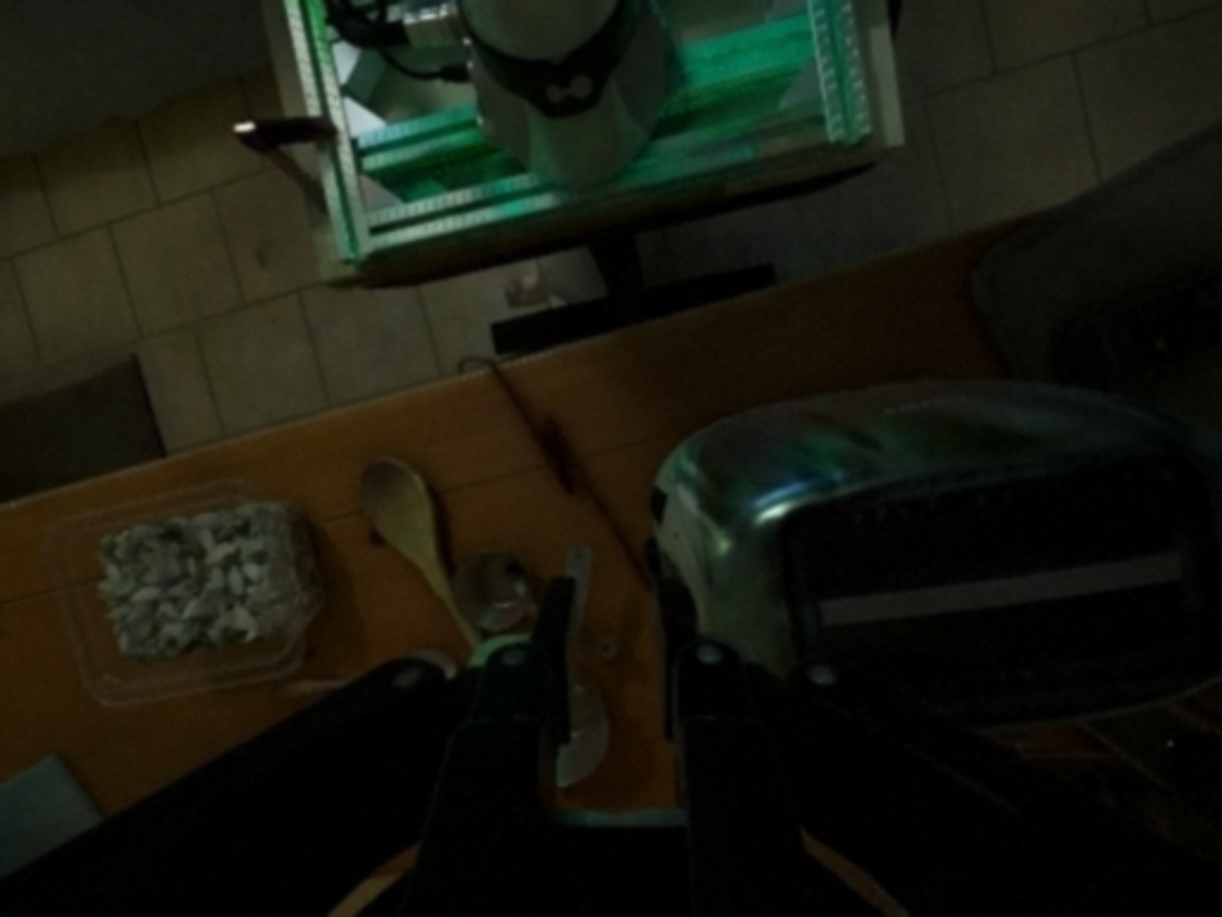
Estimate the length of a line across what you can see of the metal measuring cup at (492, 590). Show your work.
Actual size ~ 6.1 cm
Opposite edges: (481, 549), (502, 627)
Apparent size = sqrt((502 - 481)**2 + (627 - 549)**2) = 81 px
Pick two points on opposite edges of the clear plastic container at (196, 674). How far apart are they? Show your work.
Actual size ~ 14.4 cm
Opposite edges: (164, 492), (211, 689)
Apparent size = sqrt((211 - 164)**2 + (689 - 492)**2) = 203 px
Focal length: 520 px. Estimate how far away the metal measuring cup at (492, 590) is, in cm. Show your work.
Depth = focal length * actual size / apparent size = 520 * 6.1 / 81 = 39.2 cm
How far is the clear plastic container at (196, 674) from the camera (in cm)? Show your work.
Depth = focal length * actual size / apparent size = 520 * 14.4 / 203 = 36.9 cm
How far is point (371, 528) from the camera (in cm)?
42.0
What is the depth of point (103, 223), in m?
1.368
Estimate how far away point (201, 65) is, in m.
1.255
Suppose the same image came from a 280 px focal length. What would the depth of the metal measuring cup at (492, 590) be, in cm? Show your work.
Depth = focal length * actual size / apparent size = 280 * 6.1 / 81 = 21.1 cm
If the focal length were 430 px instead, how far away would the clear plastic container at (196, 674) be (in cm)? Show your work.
Depth = focal length * actual size / apparent size = 430 * 14.4 / 203 = 30.5 cm
